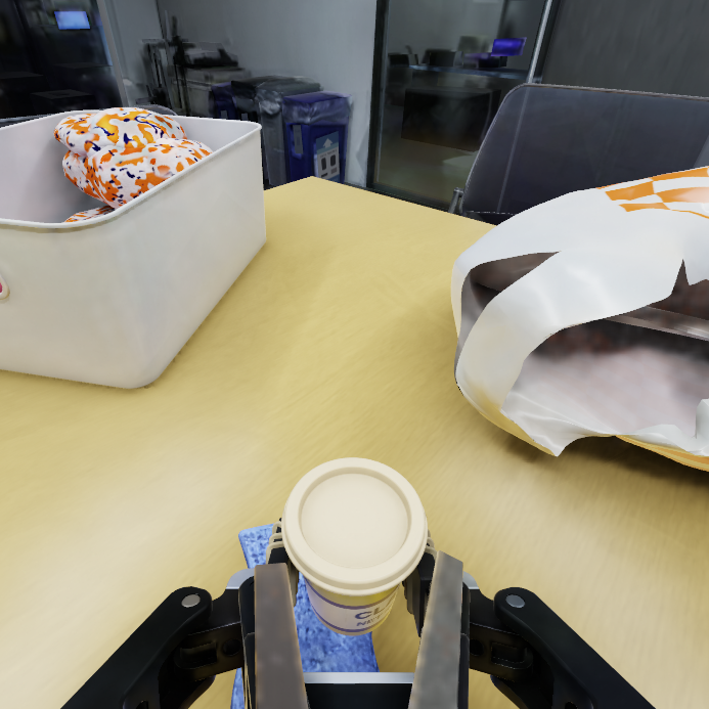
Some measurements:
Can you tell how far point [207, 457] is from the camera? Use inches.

13.4

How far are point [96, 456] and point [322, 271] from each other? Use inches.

14.2

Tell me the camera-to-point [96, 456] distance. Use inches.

13.2

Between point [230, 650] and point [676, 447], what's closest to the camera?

point [230, 650]

